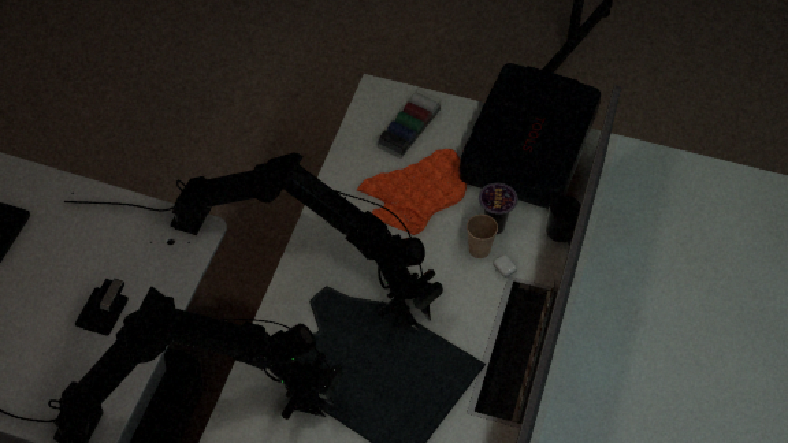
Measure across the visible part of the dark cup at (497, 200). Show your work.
True size ≈ 9.1 cm
Edges: (488, 184), (507, 217)
Size in pixels = √((507 − 488)² + (217 − 184)²) = 38 px
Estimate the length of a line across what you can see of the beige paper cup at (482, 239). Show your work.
True size ≈ 10.5 cm
Edges: (482, 215), (482, 258)
Size in pixels = 258 − 215 = 43 px
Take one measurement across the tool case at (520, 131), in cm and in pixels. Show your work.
True size ≈ 27.8 cm
Edges: (478, 115), (581, 155)
Size in pixels = √((581 − 478)² + (155 − 115)²) = 110 px
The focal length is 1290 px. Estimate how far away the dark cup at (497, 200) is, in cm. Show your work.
Distance from the camera = focal length × true size / size in pixels = 1290 × 9.1 / 38 = 308.9 cm
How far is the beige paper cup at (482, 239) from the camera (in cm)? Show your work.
Distance from the camera = focal length × true size / size in pixels = 1290 × 10.5 / 43 = 315.0 cm
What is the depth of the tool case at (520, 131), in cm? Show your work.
Distance from the camera = focal length × true size / size in pixels = 1290 × 27.8 / 110 = 326.0 cm
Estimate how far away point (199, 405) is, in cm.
365.5
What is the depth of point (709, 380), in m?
2.92
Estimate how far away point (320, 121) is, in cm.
434.6
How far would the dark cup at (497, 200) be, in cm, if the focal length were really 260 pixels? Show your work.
Distance from the camera = focal length × true size / size in pixels = 260 × 9.1 / 38 = 62.3 cm
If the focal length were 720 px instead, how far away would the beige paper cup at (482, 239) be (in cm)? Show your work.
Distance from the camera = focal length × true size / size in pixels = 720 × 10.5 / 43 = 175.8 cm
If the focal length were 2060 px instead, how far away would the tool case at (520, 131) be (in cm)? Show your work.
Distance from the camera = focal length × true size / size in pixels = 2060 × 27.8 / 110 = 520.6 cm
